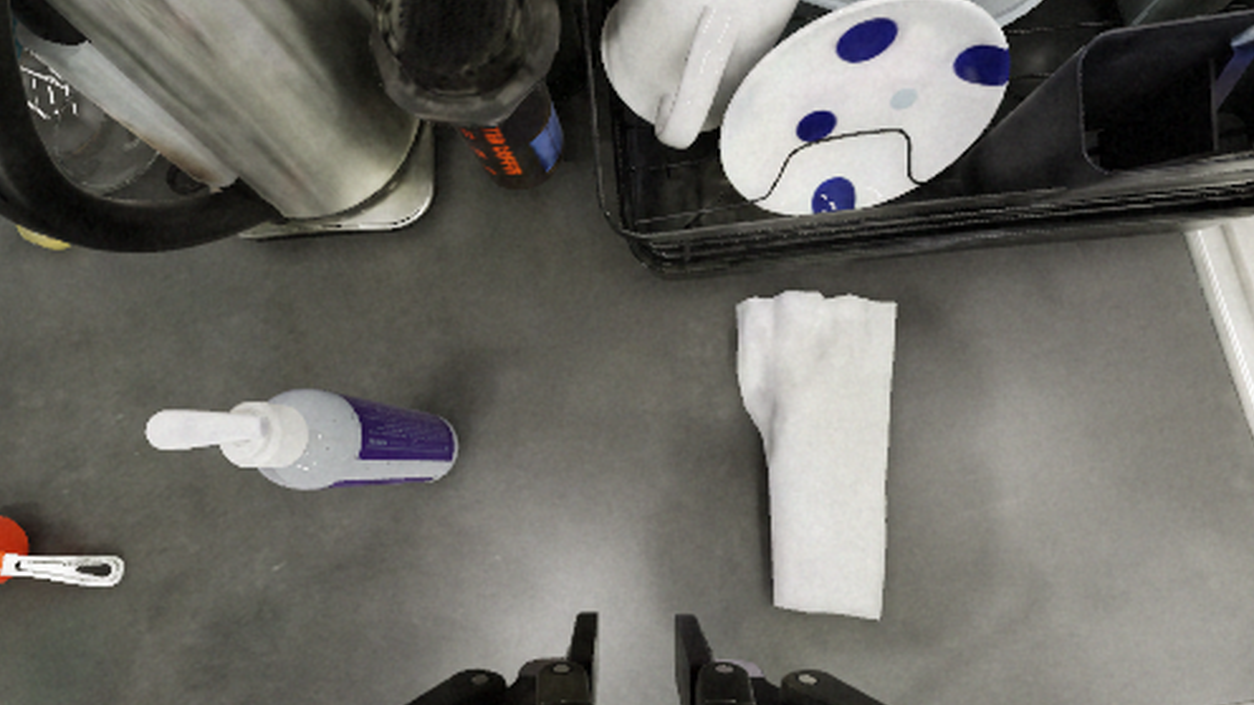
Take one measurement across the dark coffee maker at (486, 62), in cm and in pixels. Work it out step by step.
Actual size ~ 9.7 cm
Edge pixels: (372, 65), (553, 61)
Size in the image = sqrt((553 - 372)**2 + (65 - 61)**2) = 181 px
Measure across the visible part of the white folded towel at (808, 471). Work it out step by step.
Actual size ~ 20.1 cm
Edge pixels: (802, 611), (816, 293)
Size in the image = sqrt((816 - 802)**2 + (611 - 293)**2) = 318 px
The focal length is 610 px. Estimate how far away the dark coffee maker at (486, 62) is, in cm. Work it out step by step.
Depth = focal length * actual size / size in the image = 610 * 9.7 / 181 = 32.7 cm
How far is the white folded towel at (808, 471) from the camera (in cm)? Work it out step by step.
Depth = focal length * actual size / size in the image = 610 * 20.1 / 318 = 38.6 cm
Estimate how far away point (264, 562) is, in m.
0.42
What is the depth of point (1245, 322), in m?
0.37
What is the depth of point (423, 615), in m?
0.41
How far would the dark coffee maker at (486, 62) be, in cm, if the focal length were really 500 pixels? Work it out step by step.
Depth = focal length * actual size / size in the image = 500 * 9.7 / 181 = 26.8 cm
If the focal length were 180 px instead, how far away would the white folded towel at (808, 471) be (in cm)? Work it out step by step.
Depth = focal length * actual size / size in the image = 180 * 20.1 / 318 = 11.4 cm
